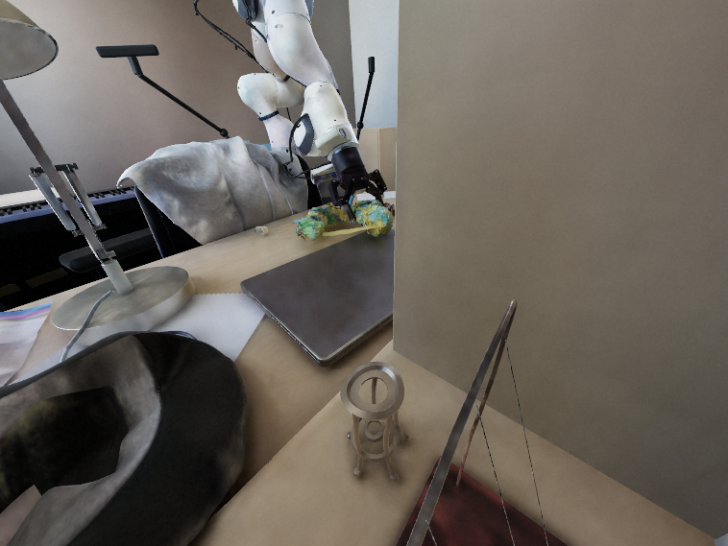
> How much distance separates the camera from the white sheet at pixel x=199, y=320? (in centimetres)
38.7
> How long would a straight line from point x=275, y=458 to the silver desk lamp at pixel x=26, y=46 be? (in centimetres)
70.4
> What distance is the grey cloth at pixel x=201, y=203 from the camera at? (in centimetres)
62.8
> Tell me: the stand at pixel x=372, y=415 or the dark grey laptop at pixel x=332, y=281, which is nearer the camera?
stand
